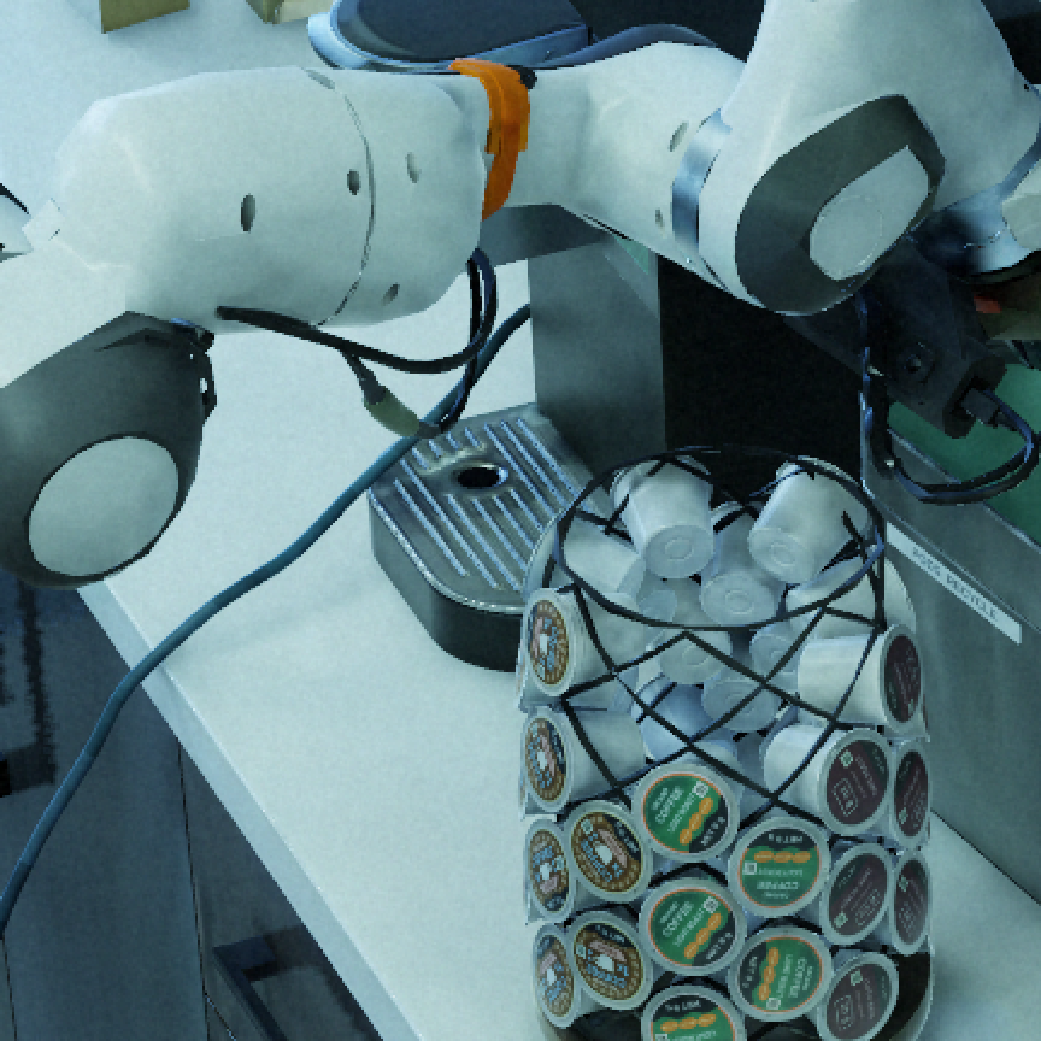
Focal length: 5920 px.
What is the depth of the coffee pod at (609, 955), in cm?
279.2
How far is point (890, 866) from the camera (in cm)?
279.7
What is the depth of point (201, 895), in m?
3.254
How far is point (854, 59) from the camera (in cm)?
262.1
